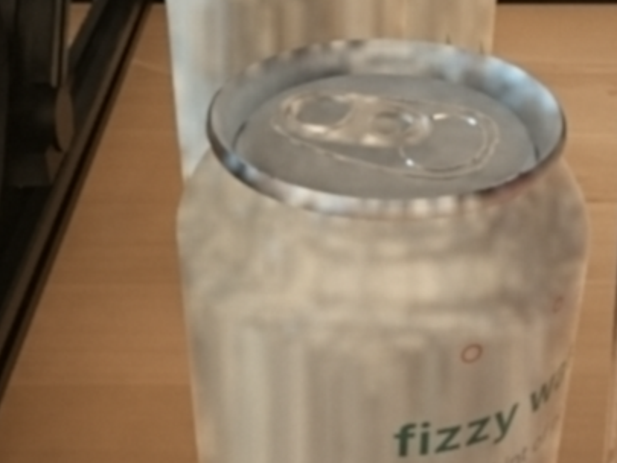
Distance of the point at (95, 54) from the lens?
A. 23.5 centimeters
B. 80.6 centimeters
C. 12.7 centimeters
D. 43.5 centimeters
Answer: D. 43.5 centimeters
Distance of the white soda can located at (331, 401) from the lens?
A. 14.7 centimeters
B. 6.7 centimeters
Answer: A. 14.7 centimeters
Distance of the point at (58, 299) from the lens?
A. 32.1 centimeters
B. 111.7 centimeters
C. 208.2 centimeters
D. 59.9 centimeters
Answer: A. 32.1 centimeters
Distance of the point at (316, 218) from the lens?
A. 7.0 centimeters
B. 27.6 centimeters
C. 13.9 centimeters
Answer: C. 13.9 centimeters
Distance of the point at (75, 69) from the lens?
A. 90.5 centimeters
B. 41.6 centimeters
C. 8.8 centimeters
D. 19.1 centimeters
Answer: B. 41.6 centimeters
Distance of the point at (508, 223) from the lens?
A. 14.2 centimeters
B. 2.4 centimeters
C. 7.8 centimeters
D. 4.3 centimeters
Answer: A. 14.2 centimeters
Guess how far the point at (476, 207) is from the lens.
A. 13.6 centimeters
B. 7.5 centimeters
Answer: A. 13.6 centimeters
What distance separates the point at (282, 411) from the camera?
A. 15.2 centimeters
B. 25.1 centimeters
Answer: A. 15.2 centimeters
